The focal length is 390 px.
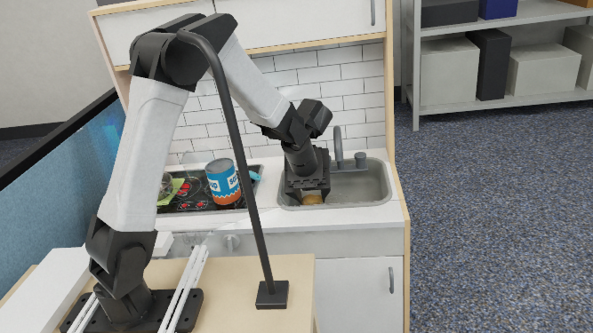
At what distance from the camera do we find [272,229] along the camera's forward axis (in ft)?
2.542

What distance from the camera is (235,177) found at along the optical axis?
2.771ft

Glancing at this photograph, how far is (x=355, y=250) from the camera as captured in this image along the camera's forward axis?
793mm

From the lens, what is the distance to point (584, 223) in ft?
4.602

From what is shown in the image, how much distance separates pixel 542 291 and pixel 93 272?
122.5cm

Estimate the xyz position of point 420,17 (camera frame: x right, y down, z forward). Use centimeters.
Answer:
(58.4, -70.7, 184.5)

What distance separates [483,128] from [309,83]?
1.509m

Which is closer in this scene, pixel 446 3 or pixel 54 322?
pixel 54 322

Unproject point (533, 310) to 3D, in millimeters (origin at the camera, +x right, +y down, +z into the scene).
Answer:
(675, 410, 1140)

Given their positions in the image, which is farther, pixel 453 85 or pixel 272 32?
pixel 453 85

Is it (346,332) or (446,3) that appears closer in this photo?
(346,332)

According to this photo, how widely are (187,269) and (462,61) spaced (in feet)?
6.124

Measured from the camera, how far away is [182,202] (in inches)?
34.80

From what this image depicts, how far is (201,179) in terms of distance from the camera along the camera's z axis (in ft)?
3.154

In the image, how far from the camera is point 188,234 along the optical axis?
31.57 inches

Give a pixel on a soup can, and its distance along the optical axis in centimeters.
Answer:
[214, 169], 83.2 centimeters

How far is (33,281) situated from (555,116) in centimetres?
234.5

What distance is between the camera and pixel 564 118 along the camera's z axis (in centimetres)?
205.0
